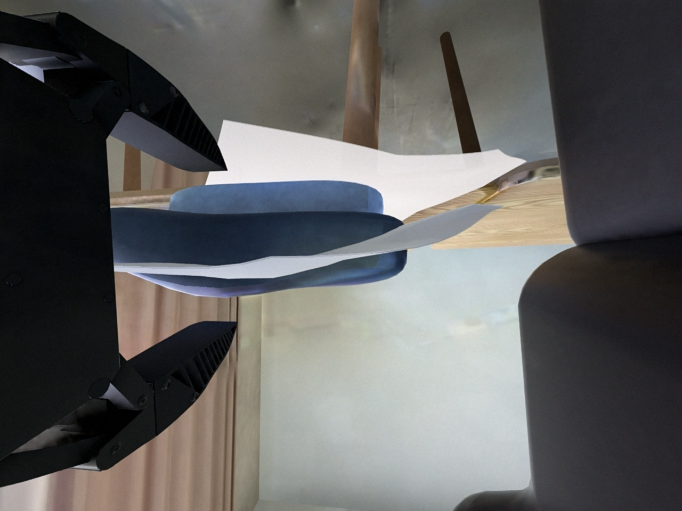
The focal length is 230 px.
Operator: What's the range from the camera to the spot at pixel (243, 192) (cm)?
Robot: 20.8 cm.
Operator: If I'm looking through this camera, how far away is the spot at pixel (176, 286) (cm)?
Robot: 12.8 cm.
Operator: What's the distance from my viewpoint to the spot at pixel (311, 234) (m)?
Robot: 0.128 m.
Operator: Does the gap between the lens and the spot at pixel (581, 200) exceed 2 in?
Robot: Yes.
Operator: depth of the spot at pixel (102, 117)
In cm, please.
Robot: 7.5 cm.
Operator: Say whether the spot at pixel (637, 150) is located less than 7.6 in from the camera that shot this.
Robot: Yes.
